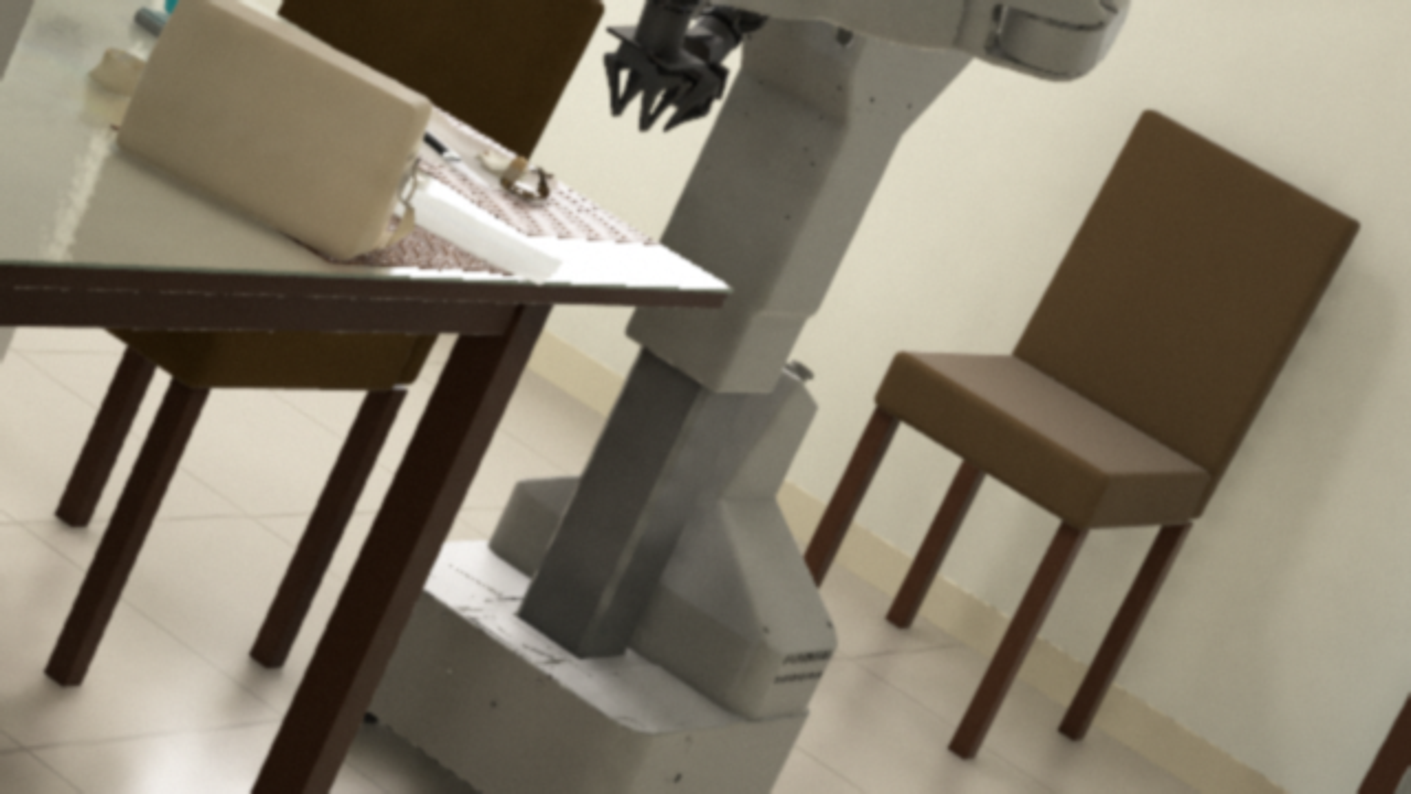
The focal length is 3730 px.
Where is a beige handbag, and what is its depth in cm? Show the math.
Pixel: (320, 179)
Edges: (224, 202), (308, 35)
Apparent size = √((308 − 224)² + (202 − 35)²) = 187 px
Physical size ≈ 19.6 cm
Distance from the camera = focal length × physical size / apparent size = 3730 × 19.6 / 187 = 391.0 cm
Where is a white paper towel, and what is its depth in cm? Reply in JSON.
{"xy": [428, 215], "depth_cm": 416.3}
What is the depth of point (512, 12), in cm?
495.2
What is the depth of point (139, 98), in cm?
383.0
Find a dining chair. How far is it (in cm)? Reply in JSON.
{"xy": [1147, 473], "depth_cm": 612.0}
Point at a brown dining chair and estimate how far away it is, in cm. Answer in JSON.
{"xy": [170, 428], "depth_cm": 465.2}
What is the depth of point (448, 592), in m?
4.988
